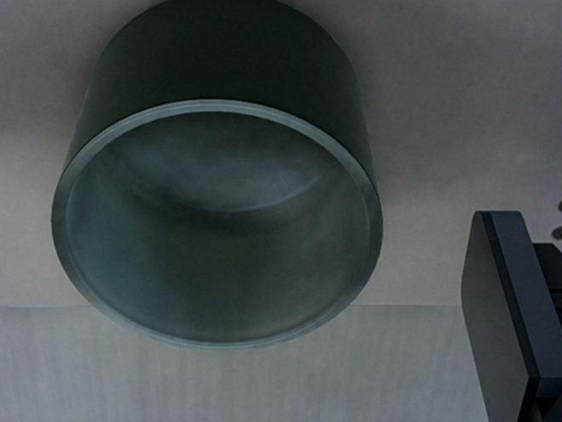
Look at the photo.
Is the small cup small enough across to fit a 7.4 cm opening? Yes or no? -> Yes.
